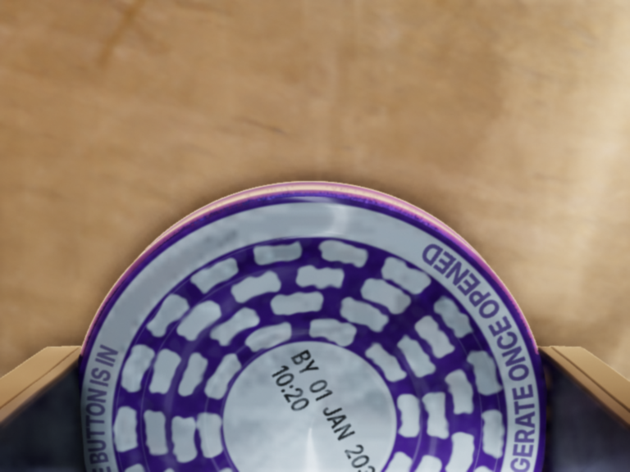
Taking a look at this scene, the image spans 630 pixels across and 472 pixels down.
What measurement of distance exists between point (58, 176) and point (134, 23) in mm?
28

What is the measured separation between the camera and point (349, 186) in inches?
3.22

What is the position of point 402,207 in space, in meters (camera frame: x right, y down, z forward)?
(0.011, -0.004, 0.076)

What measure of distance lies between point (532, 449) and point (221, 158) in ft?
0.209

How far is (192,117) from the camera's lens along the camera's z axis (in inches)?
3.72

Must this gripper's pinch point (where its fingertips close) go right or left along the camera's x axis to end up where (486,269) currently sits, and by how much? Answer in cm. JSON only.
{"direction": "right", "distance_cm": 2.3}

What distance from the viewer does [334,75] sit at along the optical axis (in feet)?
0.308

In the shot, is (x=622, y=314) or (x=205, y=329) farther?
(x=622, y=314)

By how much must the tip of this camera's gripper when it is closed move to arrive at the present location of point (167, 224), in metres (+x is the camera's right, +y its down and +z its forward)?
(-0.024, -0.027, 0.005)

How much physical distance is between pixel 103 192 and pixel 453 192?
58 millimetres

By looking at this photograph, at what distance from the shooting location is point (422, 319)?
78 mm

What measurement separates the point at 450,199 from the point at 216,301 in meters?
0.043

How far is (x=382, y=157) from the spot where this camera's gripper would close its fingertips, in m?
0.040

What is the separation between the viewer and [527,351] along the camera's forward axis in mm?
78

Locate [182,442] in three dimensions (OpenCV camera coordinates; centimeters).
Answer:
(-1.8, 2.9, 8.1)

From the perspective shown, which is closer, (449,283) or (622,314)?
(449,283)

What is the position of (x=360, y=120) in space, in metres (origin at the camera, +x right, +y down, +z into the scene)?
(0.007, -0.019, 0.095)

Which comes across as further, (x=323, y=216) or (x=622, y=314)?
(x=622, y=314)

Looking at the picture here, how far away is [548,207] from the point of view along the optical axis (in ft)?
0.317

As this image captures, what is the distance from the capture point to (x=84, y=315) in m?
0.098

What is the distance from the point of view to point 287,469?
0.082 meters

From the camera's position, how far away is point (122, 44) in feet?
0.305

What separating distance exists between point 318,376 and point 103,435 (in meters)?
0.030

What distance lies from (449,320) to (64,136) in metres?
0.067
